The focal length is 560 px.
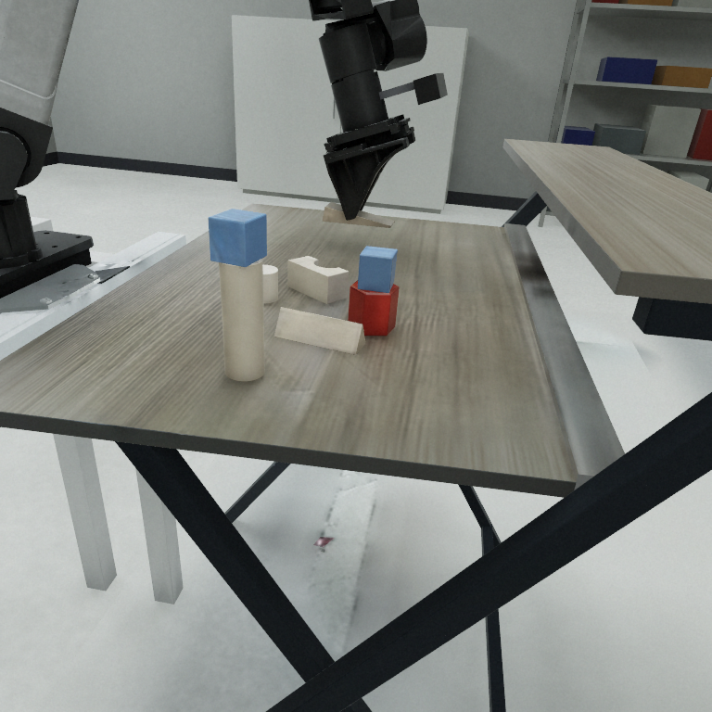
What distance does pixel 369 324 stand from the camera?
487 millimetres

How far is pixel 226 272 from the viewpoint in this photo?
1.217 feet

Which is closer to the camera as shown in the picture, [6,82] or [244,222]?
[244,222]

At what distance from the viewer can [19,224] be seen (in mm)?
531

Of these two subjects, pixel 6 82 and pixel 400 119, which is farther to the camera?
pixel 400 119

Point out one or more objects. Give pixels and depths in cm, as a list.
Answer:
- red hexagonal prism (362, 302): 47.8 cm
- wooden block (313, 277): 55.3 cm
- blue cube (241, 233): 35.5 cm
- wooden triangular prism (343, 330): 46.2 cm

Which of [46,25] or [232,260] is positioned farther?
[46,25]

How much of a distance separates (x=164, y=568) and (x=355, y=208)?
0.746 meters

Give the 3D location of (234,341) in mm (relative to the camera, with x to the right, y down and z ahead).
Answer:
(-86, -10, 393)

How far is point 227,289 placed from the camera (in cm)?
37.7

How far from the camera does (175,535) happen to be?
1027 millimetres

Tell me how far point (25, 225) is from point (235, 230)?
310 millimetres

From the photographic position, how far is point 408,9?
641 mm

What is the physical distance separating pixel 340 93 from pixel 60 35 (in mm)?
286

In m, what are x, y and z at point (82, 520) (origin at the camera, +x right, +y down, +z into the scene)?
(-0.491, 0.295, 1.002)

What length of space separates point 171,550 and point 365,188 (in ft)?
2.414

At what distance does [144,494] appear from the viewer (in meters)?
0.946

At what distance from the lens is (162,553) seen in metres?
1.005
